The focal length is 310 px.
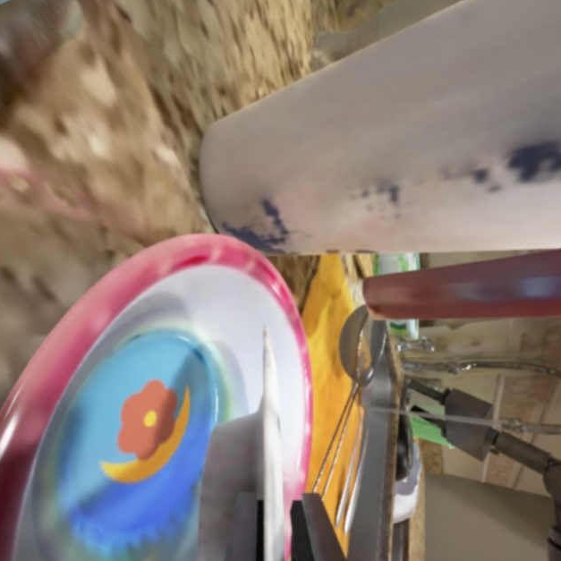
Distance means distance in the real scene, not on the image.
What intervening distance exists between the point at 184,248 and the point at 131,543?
0.108 m

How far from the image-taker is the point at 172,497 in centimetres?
12.3

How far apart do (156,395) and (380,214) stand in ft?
0.375

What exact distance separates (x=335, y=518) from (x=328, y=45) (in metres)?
0.483

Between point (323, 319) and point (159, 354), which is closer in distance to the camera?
point (159, 354)

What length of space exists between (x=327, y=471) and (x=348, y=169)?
28.4 cm

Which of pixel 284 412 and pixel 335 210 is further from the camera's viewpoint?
pixel 284 412

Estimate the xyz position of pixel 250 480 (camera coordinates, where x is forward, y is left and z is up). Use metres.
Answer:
(0.073, 0.008, -0.049)

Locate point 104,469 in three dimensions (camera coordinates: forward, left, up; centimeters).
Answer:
(9.8, 6.0, -6.4)

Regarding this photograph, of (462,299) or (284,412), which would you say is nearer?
(462,299)

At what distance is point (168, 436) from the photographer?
0.123 meters

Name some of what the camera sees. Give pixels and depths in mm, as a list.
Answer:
- thin white slab (256, 440): 81 mm
- small grey mesh strainer (364, 348): 376 mm

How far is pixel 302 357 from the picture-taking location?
0.520 ft

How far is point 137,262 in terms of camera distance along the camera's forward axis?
2.78 inches

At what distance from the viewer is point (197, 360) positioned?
0.142 metres

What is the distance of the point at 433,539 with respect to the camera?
1359 mm

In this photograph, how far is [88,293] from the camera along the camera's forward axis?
6.0cm

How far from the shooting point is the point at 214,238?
97 mm
